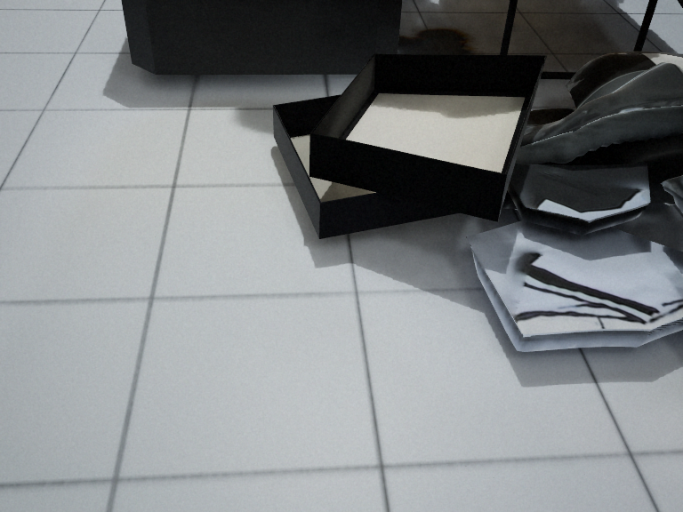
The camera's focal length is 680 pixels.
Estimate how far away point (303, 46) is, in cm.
148.7
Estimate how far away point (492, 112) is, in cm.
125.7
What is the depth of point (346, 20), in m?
1.459
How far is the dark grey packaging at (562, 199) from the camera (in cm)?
102.0
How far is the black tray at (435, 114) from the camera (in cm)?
118.7
